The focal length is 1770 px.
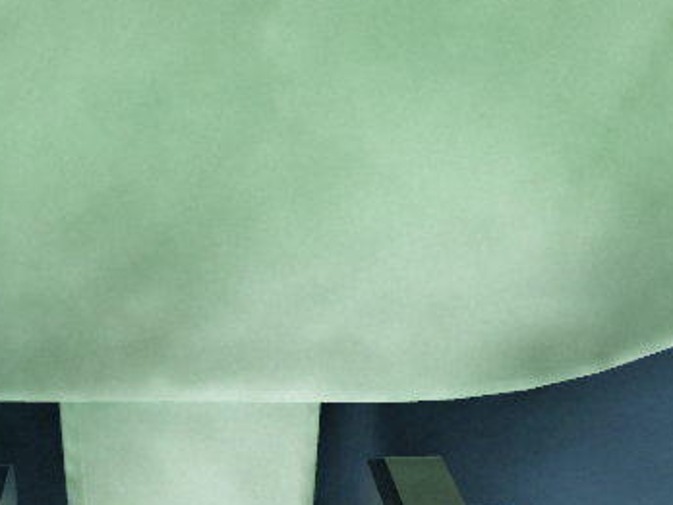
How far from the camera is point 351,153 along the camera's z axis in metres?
0.123

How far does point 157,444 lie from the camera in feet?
0.463

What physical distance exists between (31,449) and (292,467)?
0.095ft

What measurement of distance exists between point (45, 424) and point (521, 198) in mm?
54

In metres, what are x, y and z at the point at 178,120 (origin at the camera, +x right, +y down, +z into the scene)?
(-0.011, -0.009, 0.120)

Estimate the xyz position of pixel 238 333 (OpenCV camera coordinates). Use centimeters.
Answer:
(-0.7, 0.6, 13.2)

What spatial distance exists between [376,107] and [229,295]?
0.019 meters

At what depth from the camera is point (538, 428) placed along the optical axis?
163mm

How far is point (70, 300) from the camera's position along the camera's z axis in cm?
12.8

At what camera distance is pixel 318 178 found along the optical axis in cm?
12.4

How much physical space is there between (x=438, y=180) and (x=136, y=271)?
0.023 m

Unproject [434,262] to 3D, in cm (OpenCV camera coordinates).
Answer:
(0.7, 0.1, 12.9)

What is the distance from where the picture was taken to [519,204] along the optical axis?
12.7 cm

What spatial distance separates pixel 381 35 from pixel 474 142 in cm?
1.1

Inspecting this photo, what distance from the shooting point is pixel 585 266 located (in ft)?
0.428

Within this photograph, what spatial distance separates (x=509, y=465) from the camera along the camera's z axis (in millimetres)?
165

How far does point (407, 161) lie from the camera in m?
0.124

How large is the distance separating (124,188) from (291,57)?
1.5cm
